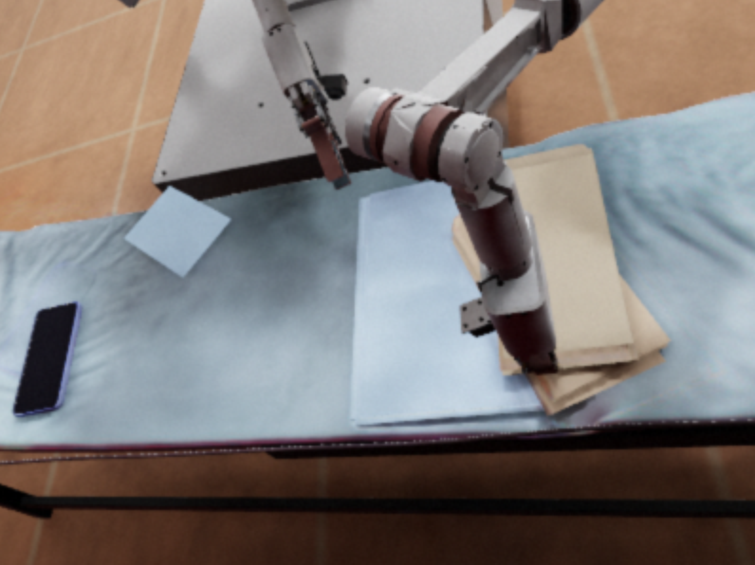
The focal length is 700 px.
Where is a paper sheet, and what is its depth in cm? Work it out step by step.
Location: (183, 237)
Edges: (153, 257), (199, 203)
Size in the image = √((199 - 153)² + (257 - 203)²) = 71 px
Physical size ≈ 10.3 cm
Depth = focal length × physical size / size in the image = 700 × 10.3 / 71 = 101.5 cm
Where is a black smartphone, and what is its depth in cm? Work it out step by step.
Location: (42, 349)
Edges: (36, 414), (60, 305)
Size in the image = √((60 - 36)² + (414 - 305)²) = 112 px
Physical size ≈ 16.0 cm
Depth = focal length × physical size / size in the image = 700 × 16.0 / 112 = 100.0 cm
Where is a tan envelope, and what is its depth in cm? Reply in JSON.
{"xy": [644, 319], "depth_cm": 67.0}
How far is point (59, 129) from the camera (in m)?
2.120
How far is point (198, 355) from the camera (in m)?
0.875
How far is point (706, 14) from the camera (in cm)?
141.0
